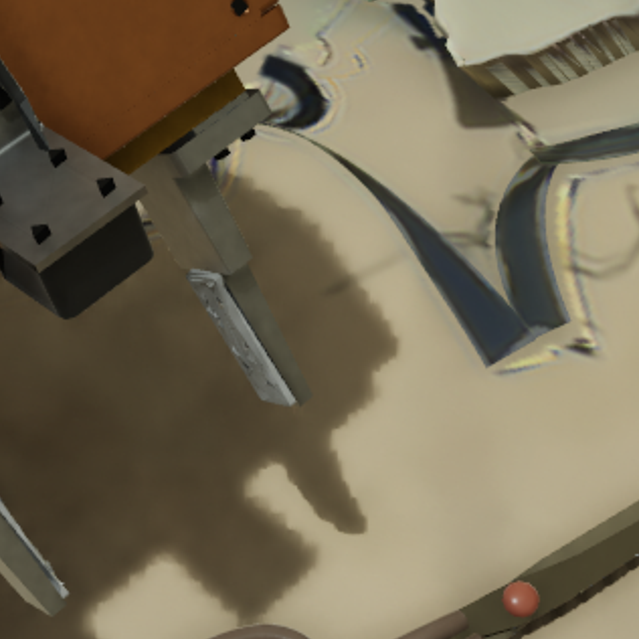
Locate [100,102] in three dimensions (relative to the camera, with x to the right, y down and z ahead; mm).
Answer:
(-46, -45, 335)

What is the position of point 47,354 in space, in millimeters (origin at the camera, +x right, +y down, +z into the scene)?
(-81, 11, 471)

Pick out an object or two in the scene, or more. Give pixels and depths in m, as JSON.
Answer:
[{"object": "brown handled scissors", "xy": [585, 553], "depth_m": 0.435}, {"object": "bent navy strip", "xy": [522, 217], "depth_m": 0.499}]

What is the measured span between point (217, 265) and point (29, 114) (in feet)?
0.216

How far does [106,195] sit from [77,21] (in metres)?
0.046

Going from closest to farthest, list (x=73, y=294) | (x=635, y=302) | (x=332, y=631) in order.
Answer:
(x=73, y=294) → (x=332, y=631) → (x=635, y=302)

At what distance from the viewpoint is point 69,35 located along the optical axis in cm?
33.1

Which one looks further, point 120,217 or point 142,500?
point 142,500

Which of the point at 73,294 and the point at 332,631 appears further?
the point at 332,631

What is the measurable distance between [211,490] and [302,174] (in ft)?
0.383

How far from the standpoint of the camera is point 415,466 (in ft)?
1.493

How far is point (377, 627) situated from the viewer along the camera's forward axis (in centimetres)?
42.8

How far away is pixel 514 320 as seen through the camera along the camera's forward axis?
47.7 centimetres

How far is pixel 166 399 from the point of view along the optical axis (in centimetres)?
46.5

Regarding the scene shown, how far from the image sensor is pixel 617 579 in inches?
17.23

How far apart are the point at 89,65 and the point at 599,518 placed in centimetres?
20.5

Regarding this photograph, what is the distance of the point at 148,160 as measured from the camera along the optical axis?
34.7cm

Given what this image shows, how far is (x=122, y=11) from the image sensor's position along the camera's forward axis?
33.6 cm
